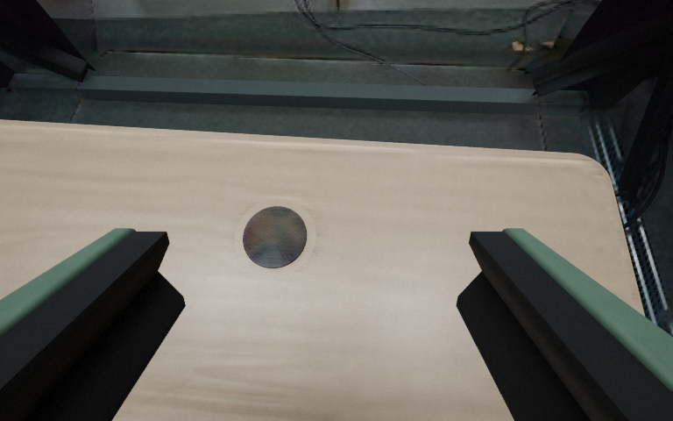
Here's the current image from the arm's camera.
**Could you figure out which of point (216, 213) and point (72, 381) is farther away?**
point (216, 213)

**Point (391, 184): less than 7 inches from camera? (yes/no)**
no

**Point (371, 181) — depth?**
9.5 inches

**Has point (181, 161) got more than 16 inches of space between it and the camera? (yes/no)**
no

**Let me know the depth of point (600, 223).**
8.9 inches

**depth of point (328, 163)**
9.7 inches

